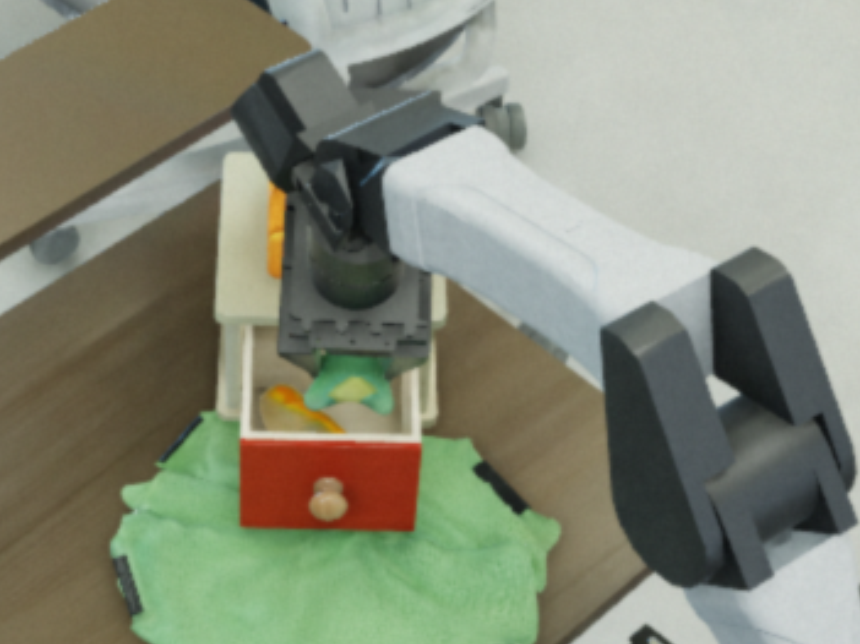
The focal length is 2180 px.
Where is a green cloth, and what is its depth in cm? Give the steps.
Position in the image: (459, 586)
Endpoints: (122, 519), (536, 602)
Apparent size = sqrt((536 - 122)^2 + (602 - 519)^2) = 422 px
Real size ≈ 26.6 cm
Distance = focal length * real size / apparent size = 2180 * 26.6 / 422 = 137.4 cm
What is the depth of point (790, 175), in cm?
266.8
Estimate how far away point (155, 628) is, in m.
1.339
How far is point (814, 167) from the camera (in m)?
2.678
